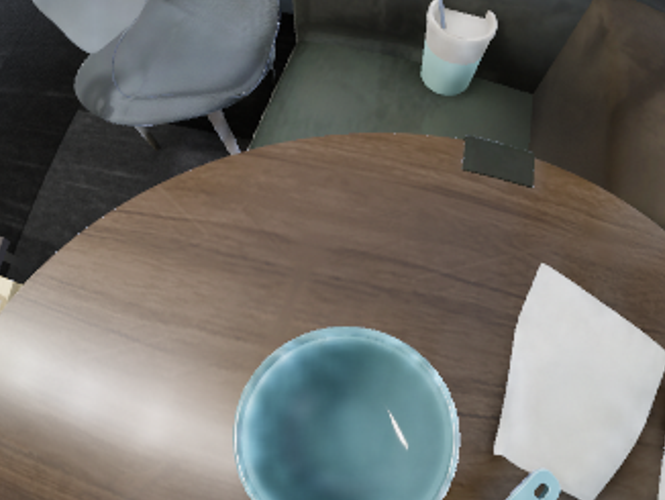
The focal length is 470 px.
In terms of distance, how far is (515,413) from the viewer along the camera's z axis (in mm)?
260

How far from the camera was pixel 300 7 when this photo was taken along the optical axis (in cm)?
111.6

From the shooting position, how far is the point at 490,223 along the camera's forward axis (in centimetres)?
29.8

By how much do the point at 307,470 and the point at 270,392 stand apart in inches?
1.15

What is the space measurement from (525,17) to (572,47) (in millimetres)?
128

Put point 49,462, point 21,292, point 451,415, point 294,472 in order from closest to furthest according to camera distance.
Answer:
point 451,415
point 294,472
point 49,462
point 21,292

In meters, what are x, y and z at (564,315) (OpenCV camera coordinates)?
(0.150, 0.040, 0.278)

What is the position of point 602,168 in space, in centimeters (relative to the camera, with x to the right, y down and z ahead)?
(44.9, -14.6, 69.6)

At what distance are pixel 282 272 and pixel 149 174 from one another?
1.378 meters

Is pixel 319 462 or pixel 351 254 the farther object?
pixel 351 254

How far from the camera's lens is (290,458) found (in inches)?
5.56

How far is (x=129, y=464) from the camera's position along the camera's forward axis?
256mm

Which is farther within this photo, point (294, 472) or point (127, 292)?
point (127, 292)

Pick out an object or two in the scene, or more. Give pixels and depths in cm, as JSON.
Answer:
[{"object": "chair", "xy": [213, 3], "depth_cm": 116.2}]

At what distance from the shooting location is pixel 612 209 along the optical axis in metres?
0.301

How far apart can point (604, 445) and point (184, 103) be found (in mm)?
1104

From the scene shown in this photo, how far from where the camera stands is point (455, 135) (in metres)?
1.135

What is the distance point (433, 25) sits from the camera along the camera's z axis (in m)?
0.955
